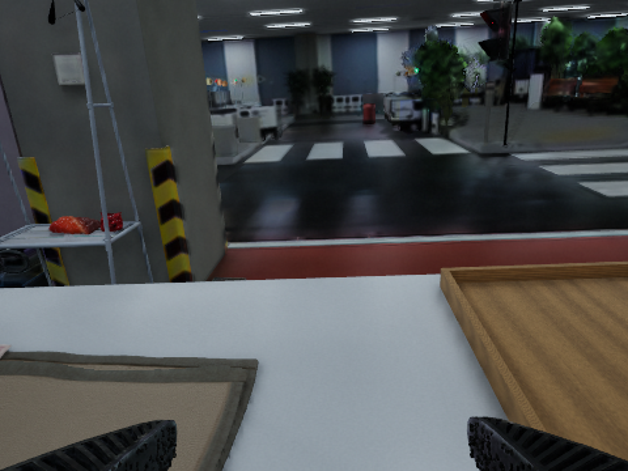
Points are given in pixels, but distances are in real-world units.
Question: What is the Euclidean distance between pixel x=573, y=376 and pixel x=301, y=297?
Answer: roughly 11.4 in

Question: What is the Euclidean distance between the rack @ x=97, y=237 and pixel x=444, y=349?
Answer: roughly 72.2 in

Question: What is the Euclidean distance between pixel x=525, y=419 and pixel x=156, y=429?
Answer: roughly 10.5 in

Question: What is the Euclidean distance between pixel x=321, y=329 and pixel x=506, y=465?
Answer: roughly 14.3 in

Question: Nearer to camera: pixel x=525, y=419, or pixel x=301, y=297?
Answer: pixel x=525, y=419

